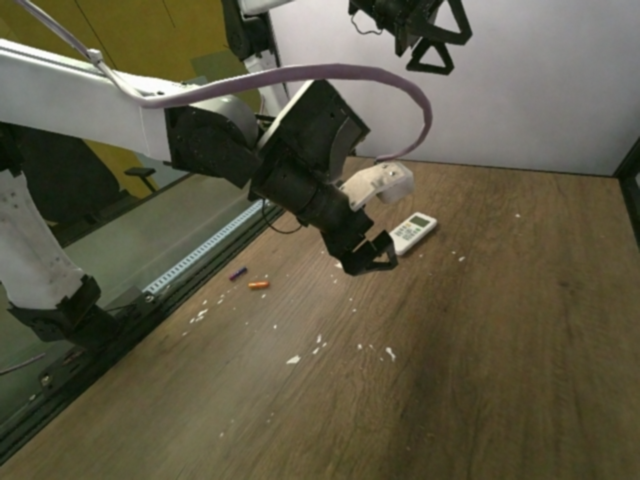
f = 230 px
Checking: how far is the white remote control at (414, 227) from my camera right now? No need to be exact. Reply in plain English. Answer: It's 51 centimetres away.
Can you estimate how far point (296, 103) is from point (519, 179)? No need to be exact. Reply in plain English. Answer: Just about 66 centimetres.
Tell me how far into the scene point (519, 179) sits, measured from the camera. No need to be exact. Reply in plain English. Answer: The camera is 59 centimetres from point (519, 179).
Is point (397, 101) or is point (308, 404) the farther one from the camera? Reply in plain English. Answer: My answer is point (397, 101).
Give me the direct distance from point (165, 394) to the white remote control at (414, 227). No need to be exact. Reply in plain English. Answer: Best guess: 55 centimetres.
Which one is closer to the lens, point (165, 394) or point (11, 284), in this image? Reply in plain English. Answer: Point (11, 284).
